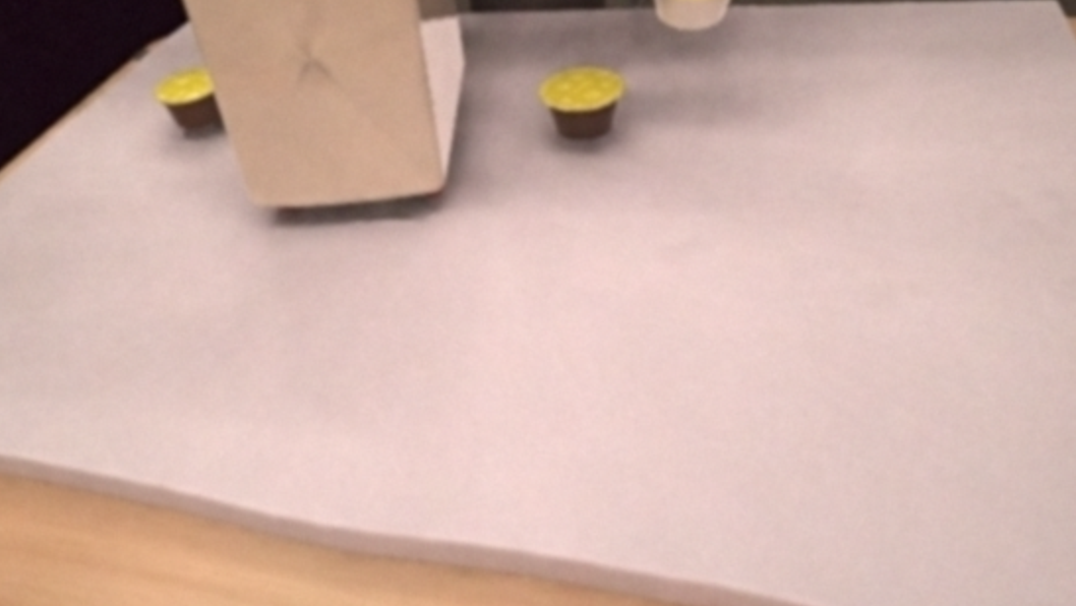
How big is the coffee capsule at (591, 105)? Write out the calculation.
True size ~ 4.3 cm
Opposite edges: (547, 105), (617, 105)
Size in pixels = 617 - 547 = 70 px
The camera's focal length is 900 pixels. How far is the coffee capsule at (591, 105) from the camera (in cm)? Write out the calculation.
Distance = focal length * true size / size in pixels = 900 * 4.3 / 70 = 55.3 cm
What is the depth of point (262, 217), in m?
0.563
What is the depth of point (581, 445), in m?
0.380
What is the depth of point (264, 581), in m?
0.375
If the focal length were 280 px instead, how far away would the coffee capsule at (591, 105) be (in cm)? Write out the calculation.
Distance = focal length * true size / size in pixels = 280 * 4.3 / 70 = 17.2 cm
